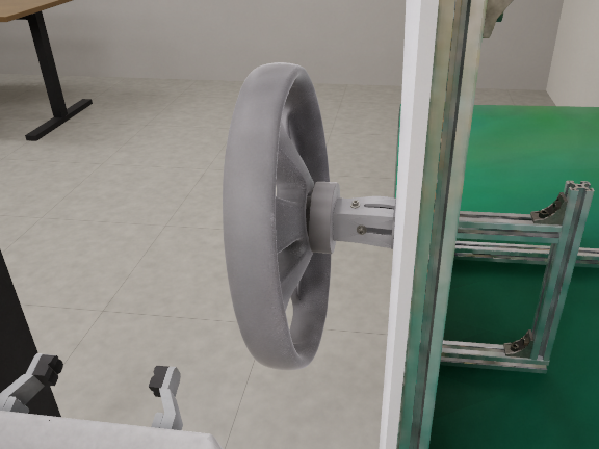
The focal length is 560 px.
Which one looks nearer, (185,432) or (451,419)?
(185,432)

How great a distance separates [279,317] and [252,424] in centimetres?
126.4

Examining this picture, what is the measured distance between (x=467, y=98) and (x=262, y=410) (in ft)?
4.984

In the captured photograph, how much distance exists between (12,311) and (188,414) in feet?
2.217

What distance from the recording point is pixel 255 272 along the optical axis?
1.373ft

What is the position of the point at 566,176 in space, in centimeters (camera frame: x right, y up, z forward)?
(48.5, 8.8, 100.2)

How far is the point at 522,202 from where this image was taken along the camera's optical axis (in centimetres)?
92.5

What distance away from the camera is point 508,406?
56.1cm

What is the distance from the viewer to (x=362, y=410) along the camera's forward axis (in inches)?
63.76

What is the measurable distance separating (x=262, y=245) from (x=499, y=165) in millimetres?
766

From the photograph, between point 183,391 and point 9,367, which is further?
point 183,391

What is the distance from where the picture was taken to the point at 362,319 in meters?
1.960

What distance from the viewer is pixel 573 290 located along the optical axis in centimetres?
71.7

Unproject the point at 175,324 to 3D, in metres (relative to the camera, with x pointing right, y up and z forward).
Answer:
(-0.430, -0.349, 1.975)

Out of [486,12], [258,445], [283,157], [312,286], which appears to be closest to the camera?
[486,12]

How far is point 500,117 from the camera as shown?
127.1cm

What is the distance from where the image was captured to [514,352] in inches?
23.12

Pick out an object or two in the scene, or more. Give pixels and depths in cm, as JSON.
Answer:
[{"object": "gray wheel", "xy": [283, 154], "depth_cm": 51.4}, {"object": "white panel", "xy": [409, 182], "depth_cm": 19.0}]
